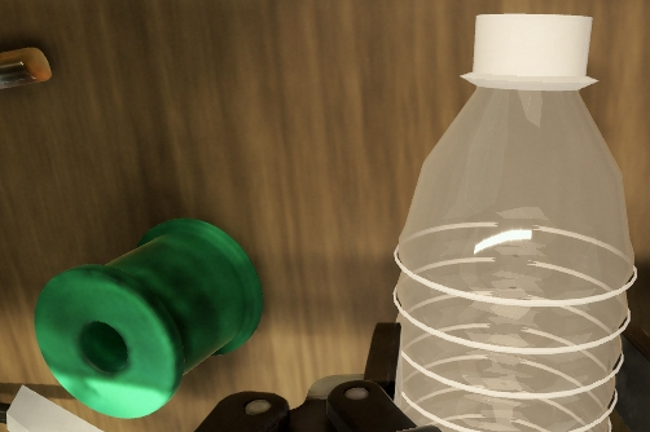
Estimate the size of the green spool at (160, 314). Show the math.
Physical size ≈ 7.1 cm
Opposite edges: (50, 370), (254, 268)
Size in pixels = √((254 - 50)² + (370 - 268)²) = 228 px
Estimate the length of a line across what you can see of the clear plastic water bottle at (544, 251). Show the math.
Physical size ≈ 5.6 cm
Opposite edges: (394, 251), (632, 251)
Size in pixels = 632 - 394 = 238 px
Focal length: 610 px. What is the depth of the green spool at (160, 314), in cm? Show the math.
Depth = focal length · physical size / size in pixels = 610 · 7.1 / 228 = 19.0 cm
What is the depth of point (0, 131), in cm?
21.4
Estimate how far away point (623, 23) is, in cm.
16.2
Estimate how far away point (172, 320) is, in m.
0.184
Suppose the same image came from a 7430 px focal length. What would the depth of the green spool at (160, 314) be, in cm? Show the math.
Depth = focal length · physical size / size in pixels = 7430 · 7.1 / 228 = 231.4 cm
